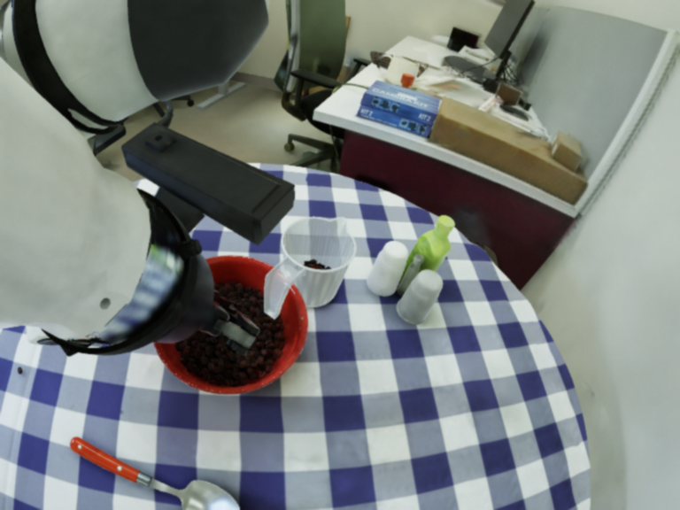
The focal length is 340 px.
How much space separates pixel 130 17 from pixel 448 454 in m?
0.426

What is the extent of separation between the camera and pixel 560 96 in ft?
3.260

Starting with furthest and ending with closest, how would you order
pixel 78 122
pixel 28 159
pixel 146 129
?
1. pixel 146 129
2. pixel 78 122
3. pixel 28 159

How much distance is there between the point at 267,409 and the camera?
318 mm

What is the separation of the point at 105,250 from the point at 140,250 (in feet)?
0.064

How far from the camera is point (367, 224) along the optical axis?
539 millimetres

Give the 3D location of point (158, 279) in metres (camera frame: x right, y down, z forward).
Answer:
(-0.085, 0.011, 0.142)

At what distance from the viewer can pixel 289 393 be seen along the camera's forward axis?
0.335 metres

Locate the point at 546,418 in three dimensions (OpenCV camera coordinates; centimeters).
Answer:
(27.3, 21.6, 35.1)

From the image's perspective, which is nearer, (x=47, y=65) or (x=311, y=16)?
(x=47, y=65)

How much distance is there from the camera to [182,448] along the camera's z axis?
0.270 m

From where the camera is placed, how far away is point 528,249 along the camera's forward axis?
2.923 ft

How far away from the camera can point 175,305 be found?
154 millimetres

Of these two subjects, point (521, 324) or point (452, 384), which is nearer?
point (452, 384)

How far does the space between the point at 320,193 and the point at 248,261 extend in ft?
0.780

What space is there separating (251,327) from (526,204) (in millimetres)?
814

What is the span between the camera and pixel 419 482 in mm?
286
